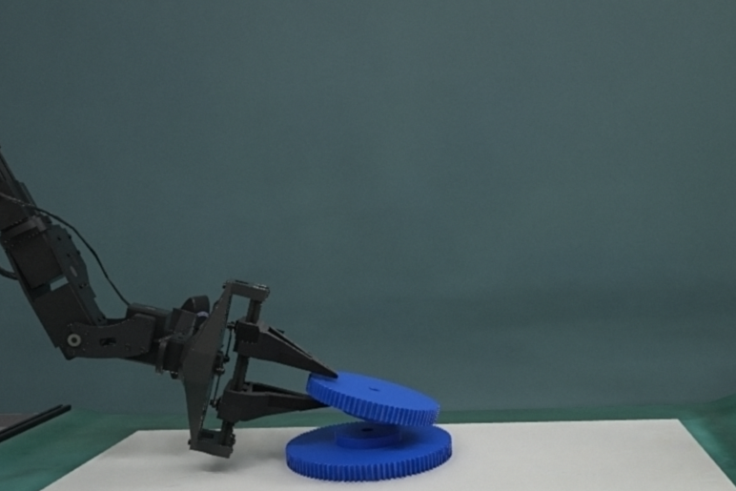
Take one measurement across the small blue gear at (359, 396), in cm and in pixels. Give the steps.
Real size ≈ 11.7 cm
Edges: (306, 383), (437, 416)
Size in the image = √((437 − 306)² + (416 − 383)²) = 135 px
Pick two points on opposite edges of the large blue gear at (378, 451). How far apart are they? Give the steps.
Real size ≈ 14.5 cm
Edges: (286, 451), (451, 451)
Size in the image = 451 − 286 = 165 px
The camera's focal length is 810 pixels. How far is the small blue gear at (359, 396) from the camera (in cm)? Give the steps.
Distance from the camera = focal length × real size ÷ size in the image = 810 × 11.7 ÷ 135 = 70.2 cm
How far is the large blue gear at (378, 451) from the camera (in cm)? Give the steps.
Distance from the camera = focal length × real size ÷ size in the image = 810 × 14.5 ÷ 165 = 71.2 cm
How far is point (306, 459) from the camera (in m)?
0.690
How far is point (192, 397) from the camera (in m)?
0.686
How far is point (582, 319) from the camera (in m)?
0.943
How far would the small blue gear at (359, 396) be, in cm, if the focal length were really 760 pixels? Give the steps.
Distance from the camera = focal length × real size ÷ size in the image = 760 × 11.7 ÷ 135 = 65.9 cm
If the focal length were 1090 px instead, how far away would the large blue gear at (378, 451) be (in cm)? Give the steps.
Distance from the camera = focal length × real size ÷ size in the image = 1090 × 14.5 ÷ 165 = 95.8 cm
